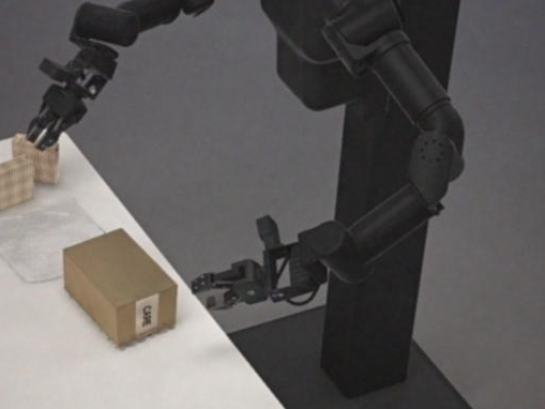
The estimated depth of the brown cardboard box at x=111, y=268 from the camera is 3.18 meters.
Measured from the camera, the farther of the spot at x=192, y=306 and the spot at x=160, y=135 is the spot at x=160, y=135.
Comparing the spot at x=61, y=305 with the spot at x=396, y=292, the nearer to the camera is the spot at x=61, y=305.
